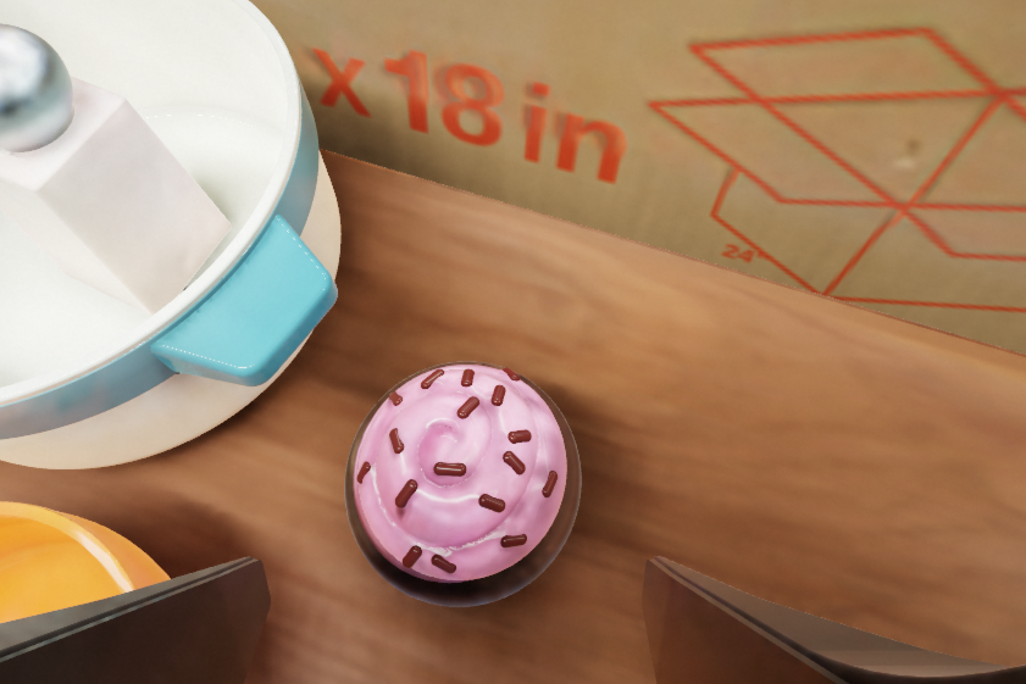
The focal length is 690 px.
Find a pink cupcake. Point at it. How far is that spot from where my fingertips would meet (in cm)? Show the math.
Where the fingertips would meet: at (455, 577), depth ≈ 12.2 cm
Pink cupcake: at (494, 474), depth ≈ 12.7 cm
Ahead = object depth - fingertip depth = 12.7 - 12.2 = 0.5 cm
Right of the fingertips ≈ 0.7 cm
Down from the fingertips ≈ -1.7 cm
Distance = √(ahead² + right² + down²) = √(0.5² + 0.7² + (-1.7)²) = 1.9 cm
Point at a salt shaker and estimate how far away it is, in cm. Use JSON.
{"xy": [72, 198], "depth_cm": 15.4}
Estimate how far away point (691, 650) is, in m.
0.093
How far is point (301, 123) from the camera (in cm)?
15.7
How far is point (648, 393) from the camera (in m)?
0.185
